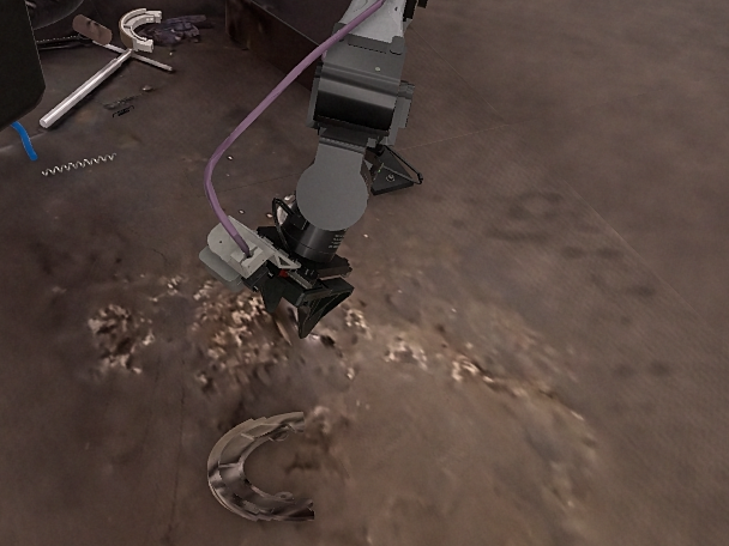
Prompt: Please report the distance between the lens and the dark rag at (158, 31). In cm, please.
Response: The distance between the camera and the dark rag at (158, 31) comes out to 123.6cm.

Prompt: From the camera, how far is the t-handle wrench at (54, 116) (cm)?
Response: Relative to the camera, the t-handle wrench at (54, 116) sits at a depth of 102.7cm.

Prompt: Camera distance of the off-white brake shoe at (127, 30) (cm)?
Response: In camera coordinates, the off-white brake shoe at (127, 30) has a depth of 120.7cm.

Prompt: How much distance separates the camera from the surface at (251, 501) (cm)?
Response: Relative to the camera, the surface at (251, 501) sits at a depth of 67.4cm.

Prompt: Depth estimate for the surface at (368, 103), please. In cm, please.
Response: The estimated depth of the surface at (368, 103) from the camera is 55.8cm.

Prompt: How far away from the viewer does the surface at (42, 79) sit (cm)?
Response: The surface at (42, 79) sits 73.4cm from the camera.

